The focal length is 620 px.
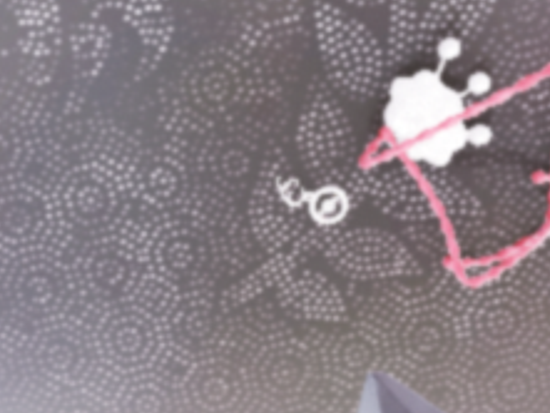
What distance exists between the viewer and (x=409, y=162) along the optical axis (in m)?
0.20

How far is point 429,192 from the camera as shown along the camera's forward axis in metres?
0.20

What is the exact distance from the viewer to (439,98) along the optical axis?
200mm

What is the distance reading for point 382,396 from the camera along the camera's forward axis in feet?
0.35

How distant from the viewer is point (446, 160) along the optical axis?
0.675ft

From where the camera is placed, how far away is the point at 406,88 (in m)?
0.20

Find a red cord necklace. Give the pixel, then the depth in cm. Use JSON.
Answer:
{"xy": [419, 95], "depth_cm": 19.8}
